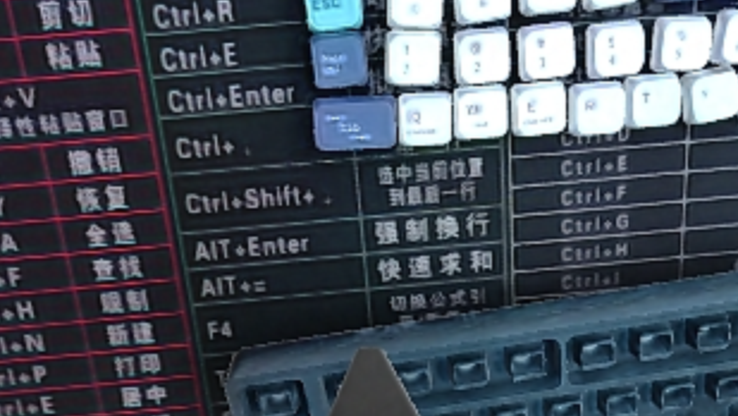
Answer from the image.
(1) depth from camera for the surface at x=428, y=352
a. 18 cm
b. 12 cm
c. 7 cm
Solution: a
(2) Quick one: depth of the surface at x=474, y=213?
a. 20 cm
b. 13 cm
c. 31 cm
d. 8 cm
Solution: a
(3) Can you tell how far the surface at x=526, y=254 is from the camera?
a. 44 cm
b. 4 cm
c. 10 cm
d. 21 cm
Solution: d
